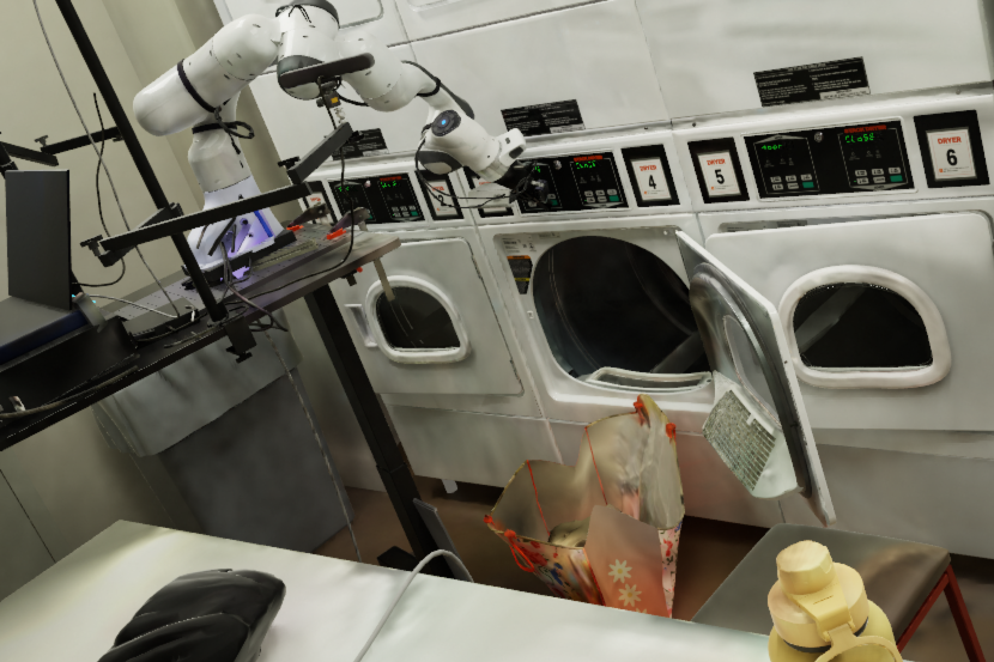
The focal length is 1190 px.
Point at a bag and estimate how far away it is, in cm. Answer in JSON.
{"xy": [526, 509], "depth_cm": 298.0}
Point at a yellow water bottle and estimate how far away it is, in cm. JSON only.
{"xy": [808, 559], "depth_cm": 85.0}
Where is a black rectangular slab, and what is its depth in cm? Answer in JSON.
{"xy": [49, 236], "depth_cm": 226.9}
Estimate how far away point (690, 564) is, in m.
2.999
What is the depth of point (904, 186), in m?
2.207
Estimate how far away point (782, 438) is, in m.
2.279
